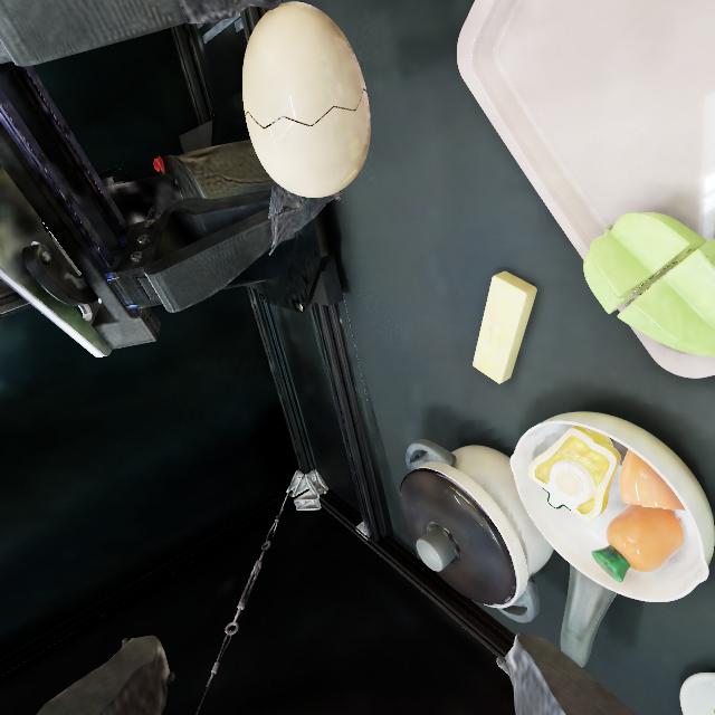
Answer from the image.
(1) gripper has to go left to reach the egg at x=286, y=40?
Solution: Yes.
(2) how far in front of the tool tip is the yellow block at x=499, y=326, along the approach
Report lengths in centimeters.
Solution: 24.0 centimeters.
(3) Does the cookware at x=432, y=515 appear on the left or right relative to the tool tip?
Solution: Right.
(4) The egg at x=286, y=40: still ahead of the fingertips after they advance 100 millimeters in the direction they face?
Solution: No.
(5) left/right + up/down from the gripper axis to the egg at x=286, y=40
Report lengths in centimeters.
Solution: 1.6 centimeters to the left; 13.8 centimeters up.
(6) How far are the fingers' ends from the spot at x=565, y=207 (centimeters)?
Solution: 23.9 centimeters.
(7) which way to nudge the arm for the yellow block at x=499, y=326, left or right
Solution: Right.
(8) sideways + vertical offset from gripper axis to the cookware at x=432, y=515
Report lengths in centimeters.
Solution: 6.2 centimeters to the right; 12.8 centimeters down.
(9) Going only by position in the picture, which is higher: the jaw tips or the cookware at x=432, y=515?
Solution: The cookware at x=432, y=515.
